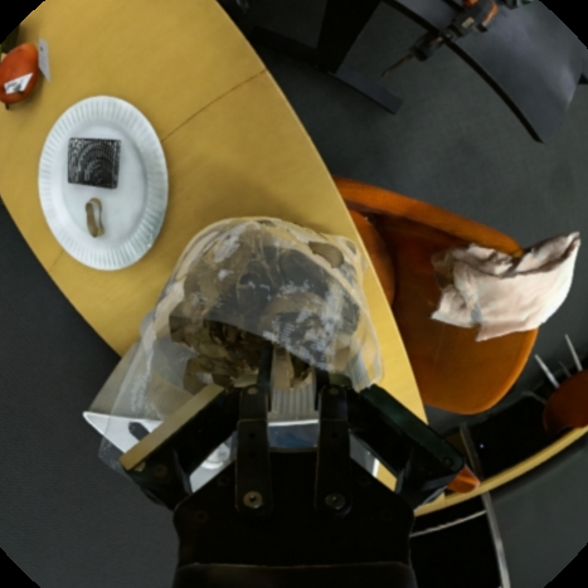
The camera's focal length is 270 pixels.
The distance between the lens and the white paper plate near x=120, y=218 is 27.4 centimetres.
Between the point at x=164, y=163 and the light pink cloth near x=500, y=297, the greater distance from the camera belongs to the light pink cloth near x=500, y=297.
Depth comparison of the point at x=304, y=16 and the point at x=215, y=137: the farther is the point at x=304, y=16.
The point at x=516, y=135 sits 73.5 centimetres from the camera.
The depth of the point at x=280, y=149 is 23.8 centimetres.
